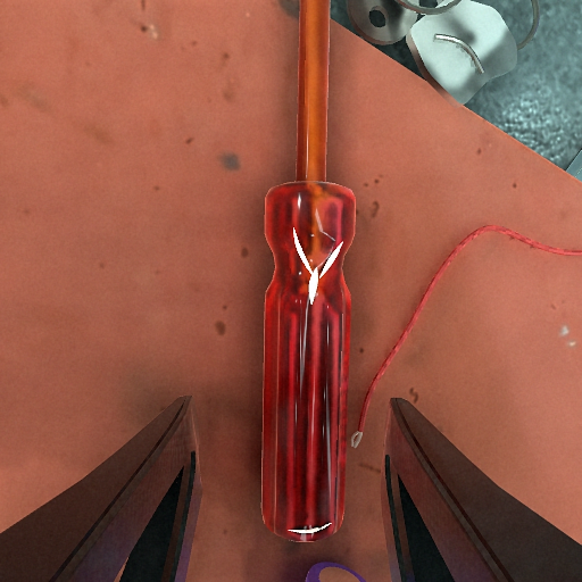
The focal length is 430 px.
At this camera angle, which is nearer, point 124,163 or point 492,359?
point 124,163

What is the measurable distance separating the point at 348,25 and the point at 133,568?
143mm

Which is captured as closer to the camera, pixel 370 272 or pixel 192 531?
pixel 192 531

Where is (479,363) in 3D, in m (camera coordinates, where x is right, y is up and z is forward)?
(0.054, -0.021, 0.123)

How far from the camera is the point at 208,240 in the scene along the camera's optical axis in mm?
108

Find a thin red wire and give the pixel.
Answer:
[570,254]

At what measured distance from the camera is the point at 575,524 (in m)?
0.13

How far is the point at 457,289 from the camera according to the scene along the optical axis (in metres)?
0.12

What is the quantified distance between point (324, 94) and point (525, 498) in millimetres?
128

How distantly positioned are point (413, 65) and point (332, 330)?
8.7cm

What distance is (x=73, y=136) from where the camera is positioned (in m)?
0.10

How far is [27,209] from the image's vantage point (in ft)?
0.33

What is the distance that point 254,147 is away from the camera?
10.8 centimetres

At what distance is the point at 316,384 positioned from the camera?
95 mm

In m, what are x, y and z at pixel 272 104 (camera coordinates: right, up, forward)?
(-0.005, 0.047, 0.108)

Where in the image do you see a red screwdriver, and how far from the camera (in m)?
(309, 338), 0.094 m

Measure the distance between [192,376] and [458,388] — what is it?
7.4 cm

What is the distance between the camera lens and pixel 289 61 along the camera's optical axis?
108 millimetres
